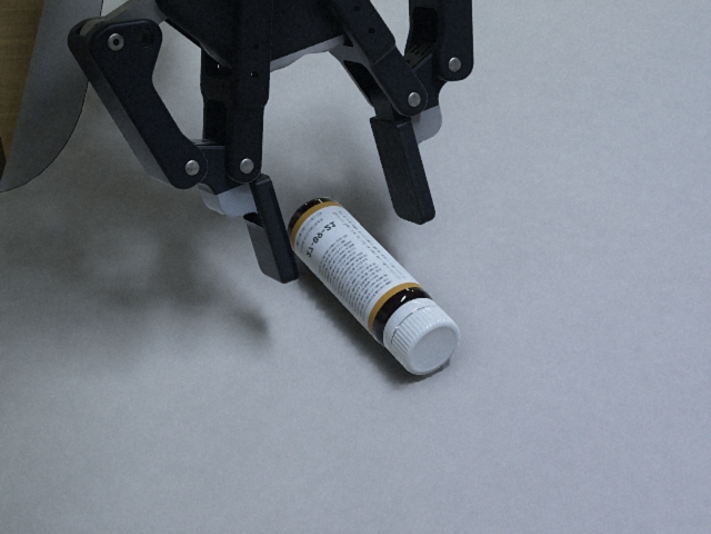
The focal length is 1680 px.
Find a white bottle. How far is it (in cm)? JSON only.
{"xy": [344, 264], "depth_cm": 58.3}
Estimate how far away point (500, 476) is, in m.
0.539
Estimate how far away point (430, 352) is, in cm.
56.5
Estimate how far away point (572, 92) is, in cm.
68.4
